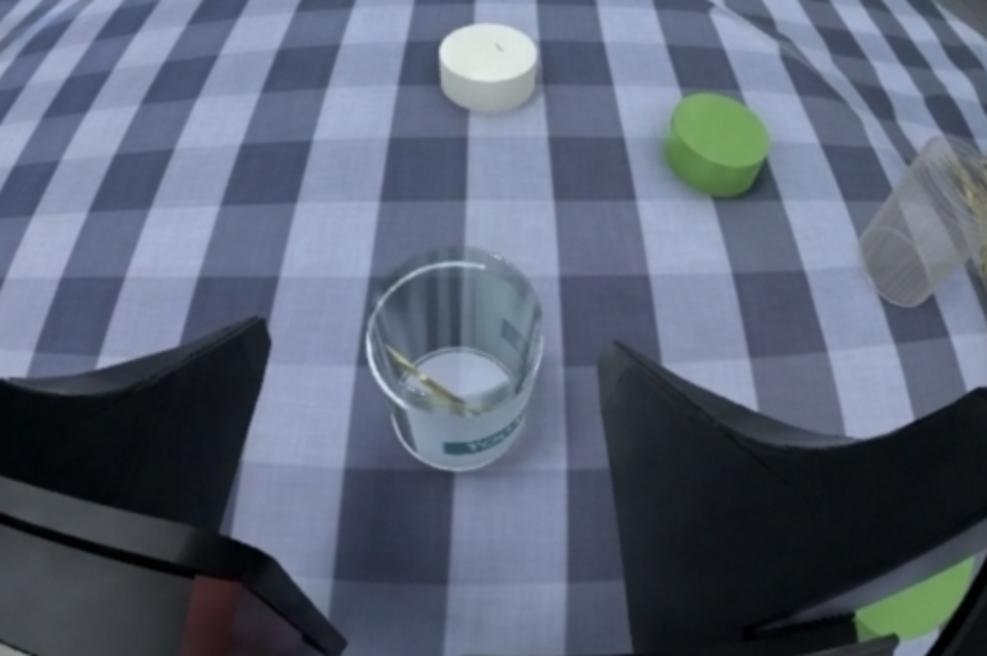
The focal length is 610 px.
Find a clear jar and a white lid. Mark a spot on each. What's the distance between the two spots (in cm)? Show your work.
Clear jar: at (462, 298), depth ≈ 19.2 cm
White lid: at (470, 79), depth ≈ 28.5 cm
Offset in the image plane ≈ 9.9 cm
Depth offset = 28.5 - 19.2 = 9.3 cm
Total distance = √(offset in the image plane² + depth offset²) = √(9.9² + 9.3²) = 13.6 cm
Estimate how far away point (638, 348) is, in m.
0.223
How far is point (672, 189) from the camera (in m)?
0.267
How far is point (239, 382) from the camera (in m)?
0.132
